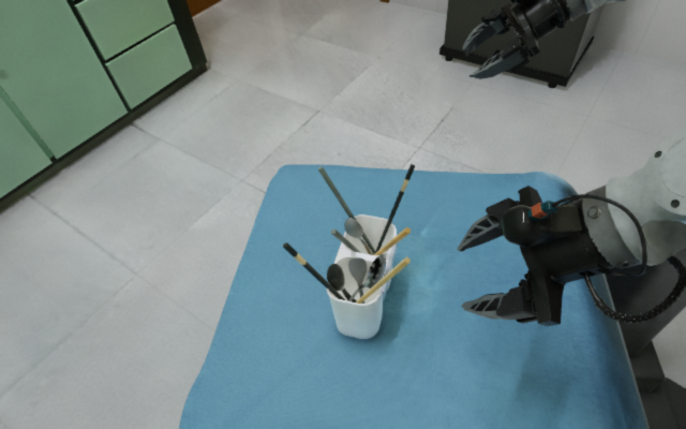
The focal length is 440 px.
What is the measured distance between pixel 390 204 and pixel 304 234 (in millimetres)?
183

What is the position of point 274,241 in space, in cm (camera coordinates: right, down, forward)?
(-13.1, 5.3, 84.2)

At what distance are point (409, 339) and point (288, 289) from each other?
22.6 cm

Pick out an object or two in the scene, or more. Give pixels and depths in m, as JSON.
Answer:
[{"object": "small silver spoon", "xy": [353, 226], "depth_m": 0.667}, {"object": "pale wooden chopstick", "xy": [397, 267], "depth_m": 0.540}, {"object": "grey chopstick", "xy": [330, 186], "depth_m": 0.656}, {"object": "dark spoon", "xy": [336, 280], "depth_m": 0.630}, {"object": "black chopstick", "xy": [391, 216], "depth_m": 0.677}]

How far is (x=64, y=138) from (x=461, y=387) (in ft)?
5.94

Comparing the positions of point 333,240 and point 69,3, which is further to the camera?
point 69,3

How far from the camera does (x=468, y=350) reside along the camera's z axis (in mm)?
673

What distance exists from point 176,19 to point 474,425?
204.5 cm

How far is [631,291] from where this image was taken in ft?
2.76

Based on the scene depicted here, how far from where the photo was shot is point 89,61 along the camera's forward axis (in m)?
1.73

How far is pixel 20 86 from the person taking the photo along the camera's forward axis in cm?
157.0

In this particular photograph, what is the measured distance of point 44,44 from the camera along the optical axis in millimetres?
1579

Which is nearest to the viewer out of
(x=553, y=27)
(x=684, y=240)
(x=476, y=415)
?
(x=684, y=240)

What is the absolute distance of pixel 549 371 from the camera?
0.64 meters

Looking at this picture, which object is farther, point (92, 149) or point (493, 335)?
point (92, 149)

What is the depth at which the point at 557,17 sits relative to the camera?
2.288ft

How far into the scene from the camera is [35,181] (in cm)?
176.8

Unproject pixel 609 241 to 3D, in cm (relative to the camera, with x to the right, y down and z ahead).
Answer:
(22.5, 2.3, 37.0)
